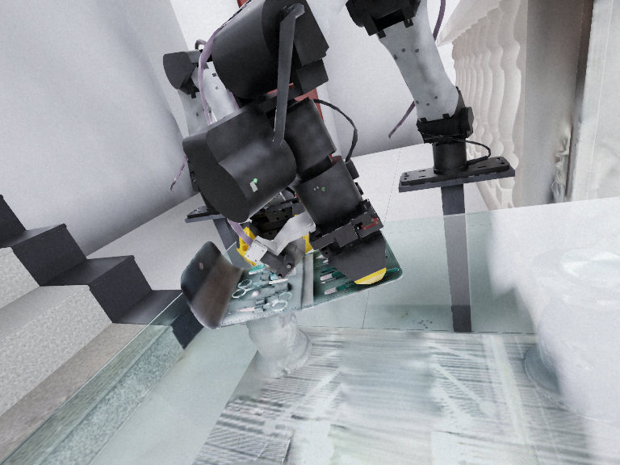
Input: How far off is the point at x=424, y=56 from whoever took this picture (cm)? Answer in a sentence.
Output: Judging by eye, the point at x=424, y=56 is 41.8 cm from the camera.
Input: How far is the dark green manicure case at x=207, y=284 from me, looking through this camera (cm)? Answer in a sentence.
Output: The photo places the dark green manicure case at x=207, y=284 at a depth of 39.3 cm.
Input: From the dark green manicure case at x=207, y=284, how far is the point at x=248, y=102 (cm)? Answer in a sentence.
Output: The estimated distance from the point at x=248, y=102 to the dark green manicure case at x=207, y=284 is 24.2 cm.
